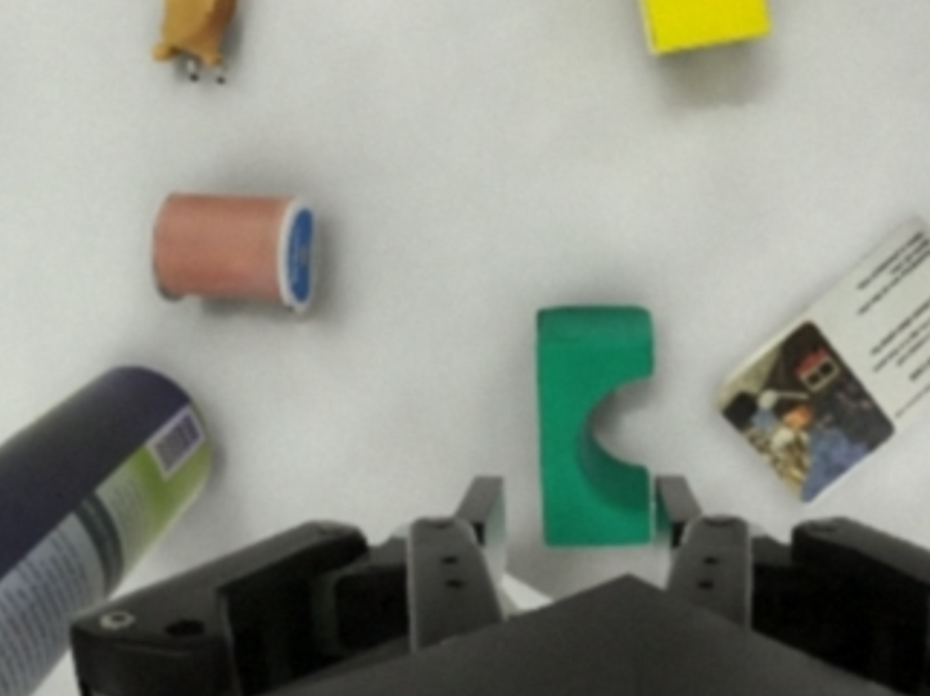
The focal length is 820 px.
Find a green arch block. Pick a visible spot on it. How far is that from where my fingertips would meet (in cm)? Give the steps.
Where the fingertips would meet: pixel (580, 520), depth ≈ 18.5 cm
Green arch block: pixel (573, 492), depth ≈ 21.3 cm
Forward = object depth − fingertip depth = 21.3 − 18.5 = 2.8 cm
Right of the fingertips ≈ -0.2 cm
Down from the fingertips ≈ 0.1 cm
Total distance = √(forward² + right² + down²) = √(2.8² + (-0.2)² + 0.1²) = 2.8 cm
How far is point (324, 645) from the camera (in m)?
0.13
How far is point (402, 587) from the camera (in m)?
0.13
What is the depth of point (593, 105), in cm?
21.8
